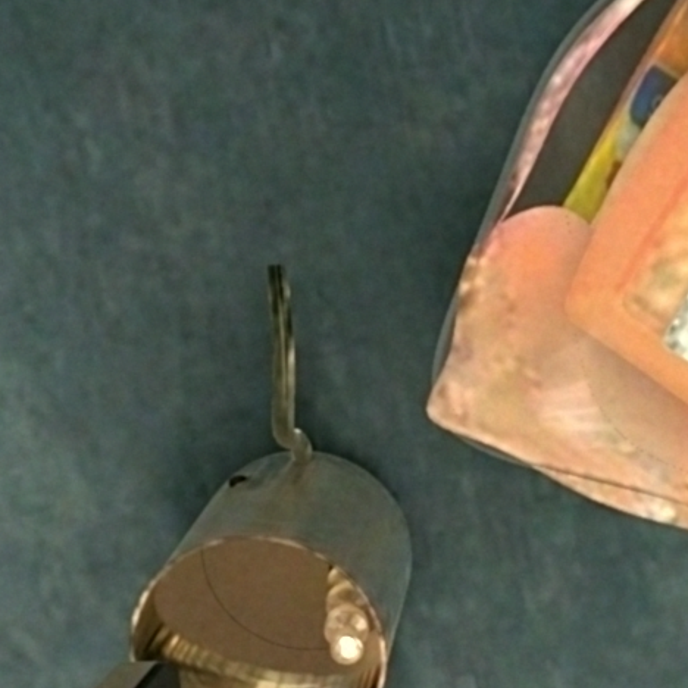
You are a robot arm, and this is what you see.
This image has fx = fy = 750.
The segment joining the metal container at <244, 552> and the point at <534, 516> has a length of 4.0 in.
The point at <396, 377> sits 10.1 in from the camera.
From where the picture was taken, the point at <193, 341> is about 10.4 in away.
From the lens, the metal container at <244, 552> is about 10.4 in away.
